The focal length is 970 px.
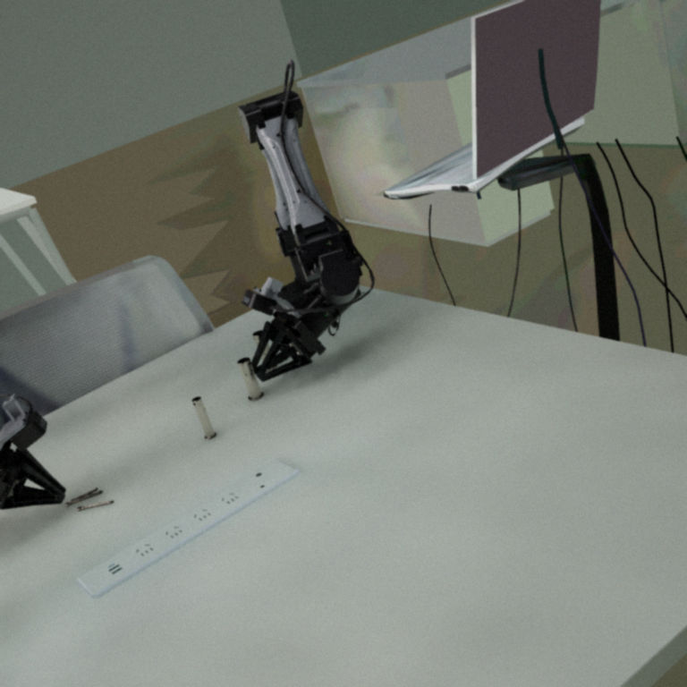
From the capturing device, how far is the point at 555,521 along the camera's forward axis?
3.290ft

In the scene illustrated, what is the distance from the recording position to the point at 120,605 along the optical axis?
1.090 meters

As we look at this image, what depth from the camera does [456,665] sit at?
33.72 inches

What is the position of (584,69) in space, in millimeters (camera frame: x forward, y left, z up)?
(1684, -418, 475)

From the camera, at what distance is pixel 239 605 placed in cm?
102.7

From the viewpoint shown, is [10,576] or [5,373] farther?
[5,373]

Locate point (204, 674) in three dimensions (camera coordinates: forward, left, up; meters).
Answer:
(0.942, 0.135, -0.320)

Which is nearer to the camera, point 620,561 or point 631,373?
point 620,561

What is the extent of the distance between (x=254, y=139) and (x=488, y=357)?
53.2 centimetres

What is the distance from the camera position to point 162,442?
1449 mm

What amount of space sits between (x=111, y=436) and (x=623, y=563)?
87.3 cm

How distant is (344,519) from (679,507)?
14.49 inches

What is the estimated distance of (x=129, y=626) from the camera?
1.048 meters

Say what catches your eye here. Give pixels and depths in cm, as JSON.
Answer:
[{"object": "silver metal pin", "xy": [252, 385], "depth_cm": 148.3}, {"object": "long white strip", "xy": [167, 536], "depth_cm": 118.8}]

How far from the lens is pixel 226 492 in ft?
4.086

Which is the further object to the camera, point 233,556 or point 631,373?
point 631,373

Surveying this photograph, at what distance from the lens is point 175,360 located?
68.88 inches

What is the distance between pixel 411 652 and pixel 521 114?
99.7 cm
